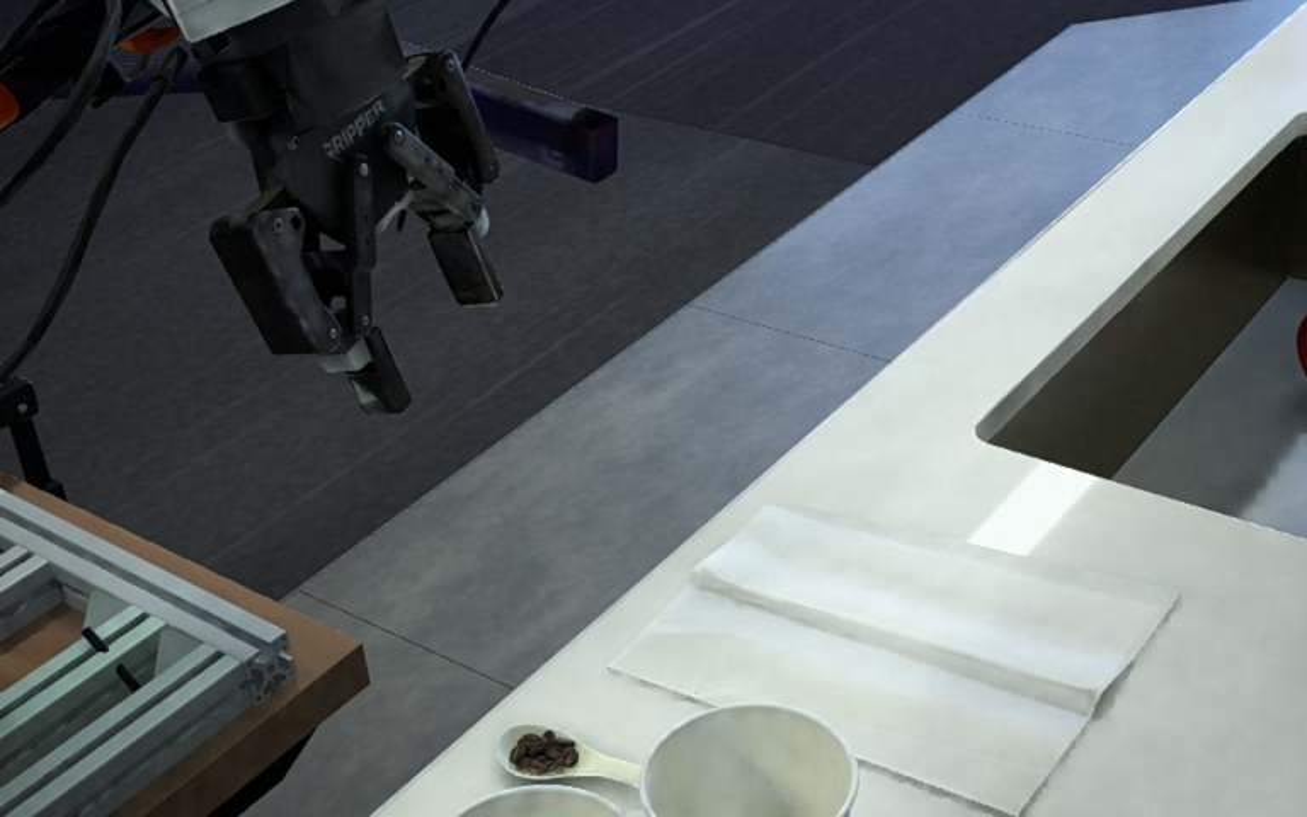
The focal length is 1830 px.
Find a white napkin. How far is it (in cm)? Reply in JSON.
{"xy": [1003, 634], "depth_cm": 96.8}
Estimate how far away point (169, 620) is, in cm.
119.5
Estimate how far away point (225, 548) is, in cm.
262.6
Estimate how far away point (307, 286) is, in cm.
66.9
